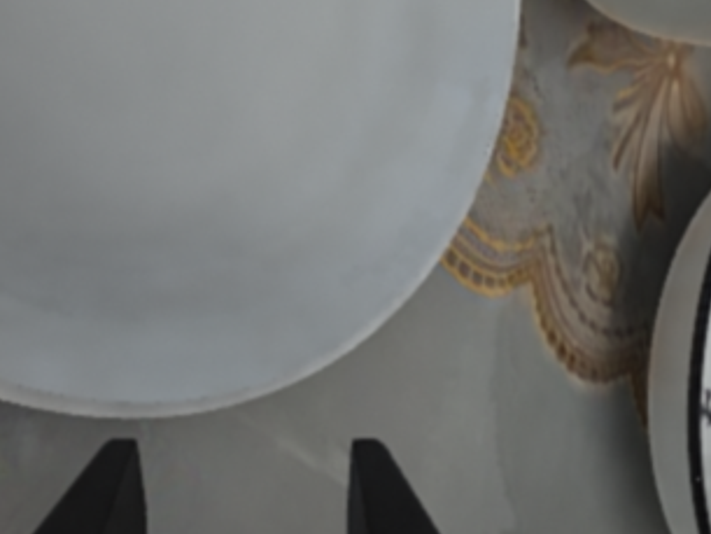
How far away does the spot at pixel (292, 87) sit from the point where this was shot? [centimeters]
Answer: Looks like 20.3cm.
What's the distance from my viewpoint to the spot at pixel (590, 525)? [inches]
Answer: I'd estimate 11.6in.
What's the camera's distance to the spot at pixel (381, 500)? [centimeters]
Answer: 8.6cm or so.
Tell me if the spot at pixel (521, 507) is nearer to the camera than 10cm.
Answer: no
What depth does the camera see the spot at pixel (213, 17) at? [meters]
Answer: The depth is 0.190m.
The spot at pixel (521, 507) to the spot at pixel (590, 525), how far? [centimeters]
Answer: Roughly 3.7cm.
